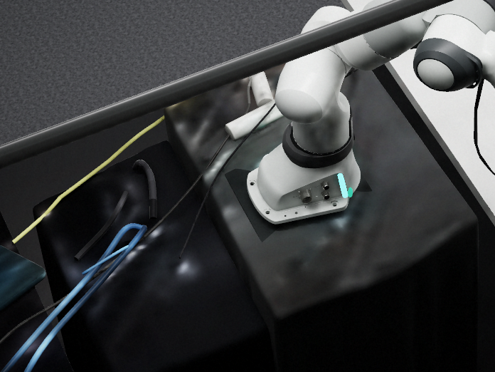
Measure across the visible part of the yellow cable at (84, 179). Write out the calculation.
Physical size ~ 40.6 cm
Endpoints: (14, 238), (162, 116)
Size in the image = sqrt((162 - 14)**2 + (238 - 116)**2) = 192 px
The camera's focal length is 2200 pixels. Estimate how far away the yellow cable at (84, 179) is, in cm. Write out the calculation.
Depth = focal length * physical size / size in the image = 2200 * 40.6 / 192 = 465.2 cm
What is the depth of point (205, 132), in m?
4.480
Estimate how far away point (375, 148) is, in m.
4.434
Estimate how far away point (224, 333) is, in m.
4.258
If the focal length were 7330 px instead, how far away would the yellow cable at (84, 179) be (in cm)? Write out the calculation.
Depth = focal length * physical size / size in the image = 7330 * 40.6 / 192 = 1550.0 cm
